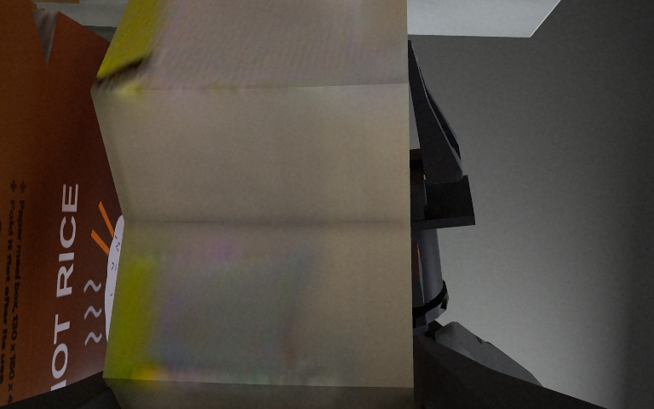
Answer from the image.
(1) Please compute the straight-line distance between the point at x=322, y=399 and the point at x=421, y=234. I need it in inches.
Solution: 13.4 inches
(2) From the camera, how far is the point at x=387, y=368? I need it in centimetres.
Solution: 10.3 centimetres
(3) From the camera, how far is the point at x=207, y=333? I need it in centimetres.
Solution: 10.8 centimetres
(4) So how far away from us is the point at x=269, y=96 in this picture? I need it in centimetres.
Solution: 10.2 centimetres
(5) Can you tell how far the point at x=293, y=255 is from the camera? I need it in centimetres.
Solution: 11.1 centimetres
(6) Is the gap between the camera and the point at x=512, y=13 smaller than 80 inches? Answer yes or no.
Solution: yes
